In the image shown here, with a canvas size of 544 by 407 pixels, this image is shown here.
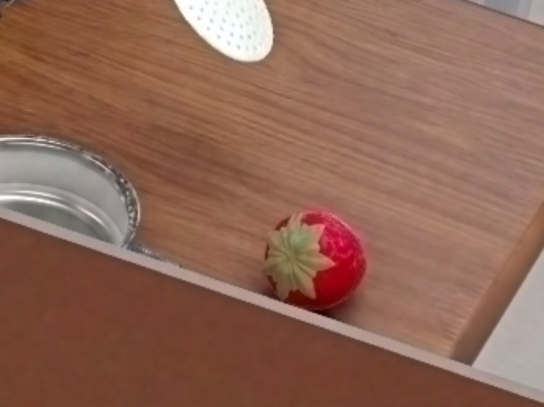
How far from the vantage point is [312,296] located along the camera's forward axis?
764 mm

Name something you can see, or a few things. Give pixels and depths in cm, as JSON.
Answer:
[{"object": "red strawberry", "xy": [320, 274], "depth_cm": 76.3}, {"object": "white skimmer", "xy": [234, 18], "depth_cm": 79.6}]

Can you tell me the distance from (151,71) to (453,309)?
20.4 cm

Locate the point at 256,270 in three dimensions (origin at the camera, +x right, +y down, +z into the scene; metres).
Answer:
(-0.007, 0.028, 0.805)

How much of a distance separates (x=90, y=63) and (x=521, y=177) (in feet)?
0.687

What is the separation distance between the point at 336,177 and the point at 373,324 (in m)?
0.098

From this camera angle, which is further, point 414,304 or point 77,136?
point 77,136

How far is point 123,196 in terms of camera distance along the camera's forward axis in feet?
2.601

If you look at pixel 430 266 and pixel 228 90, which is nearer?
pixel 430 266

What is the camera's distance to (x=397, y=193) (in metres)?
0.857

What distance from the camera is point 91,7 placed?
0.948 m

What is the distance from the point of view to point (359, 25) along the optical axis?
3.152 feet

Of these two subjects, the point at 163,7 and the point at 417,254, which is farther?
the point at 163,7

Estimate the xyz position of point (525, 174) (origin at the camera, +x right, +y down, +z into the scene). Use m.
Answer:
(0.116, -0.013, 0.878)

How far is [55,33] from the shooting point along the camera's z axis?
92.6 cm

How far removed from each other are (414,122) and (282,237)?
15.2 cm

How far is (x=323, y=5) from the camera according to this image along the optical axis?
97.2cm

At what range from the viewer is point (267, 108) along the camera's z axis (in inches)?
35.31
